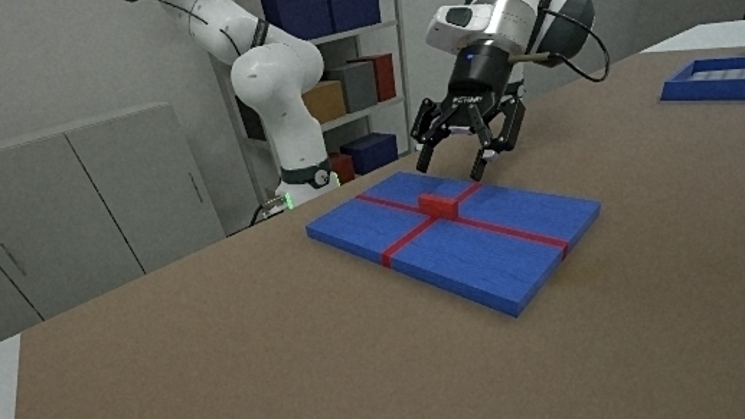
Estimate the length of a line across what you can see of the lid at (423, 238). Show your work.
Physical size ~ 33.8 cm
Edges: (311, 222), (563, 260)
Size in the image = sqrt((563 - 311)**2 + (260 - 222)**2) = 255 px
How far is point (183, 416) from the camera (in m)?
0.333
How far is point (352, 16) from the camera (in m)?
1.981
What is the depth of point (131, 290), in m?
0.547
